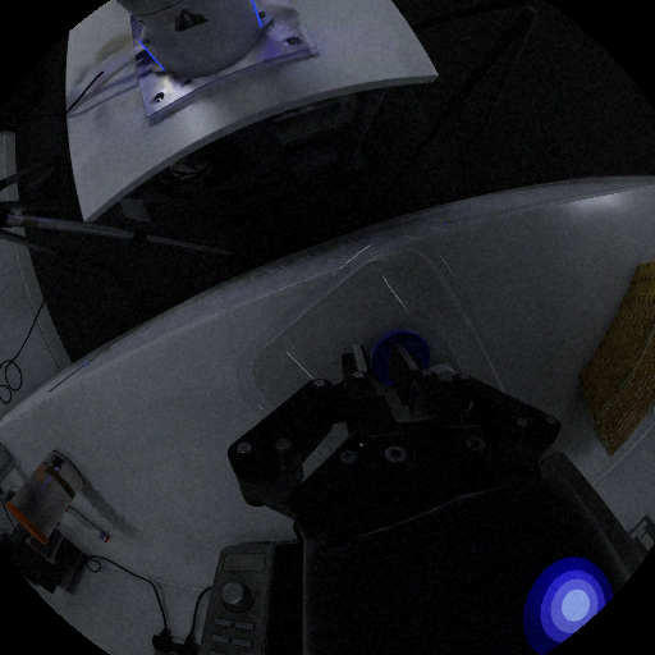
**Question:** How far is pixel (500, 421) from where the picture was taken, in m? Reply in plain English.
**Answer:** From where the picture was taken, pixel (500, 421) is about 0.095 m away.

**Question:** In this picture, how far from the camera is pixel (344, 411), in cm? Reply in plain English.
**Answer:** Along the camera's viewing axis, pixel (344, 411) is 11.9 cm out.

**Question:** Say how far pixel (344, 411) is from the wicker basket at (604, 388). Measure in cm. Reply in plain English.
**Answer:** Going straight from pixel (344, 411) to the wicker basket at (604, 388) covers 26.1 cm.

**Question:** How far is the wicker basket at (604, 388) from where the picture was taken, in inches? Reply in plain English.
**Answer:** The distance between the lens and the wicker basket at (604, 388) is 6.2 in.

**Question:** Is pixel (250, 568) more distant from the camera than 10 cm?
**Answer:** yes

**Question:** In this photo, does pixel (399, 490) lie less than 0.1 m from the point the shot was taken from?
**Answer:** yes

